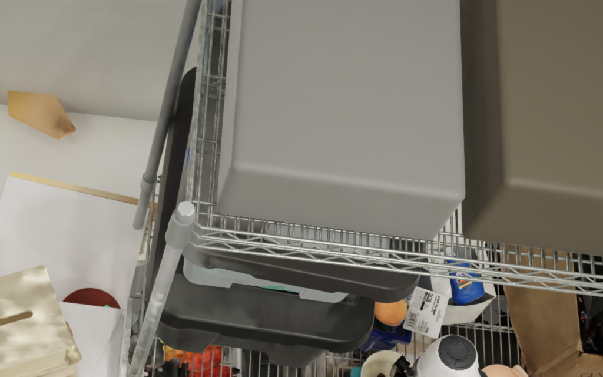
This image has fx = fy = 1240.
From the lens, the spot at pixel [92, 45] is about 3.29 m away.
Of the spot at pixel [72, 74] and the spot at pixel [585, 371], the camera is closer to the spot at pixel [585, 371].
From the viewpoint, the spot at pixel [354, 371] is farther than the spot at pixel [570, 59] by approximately 0.77 m.
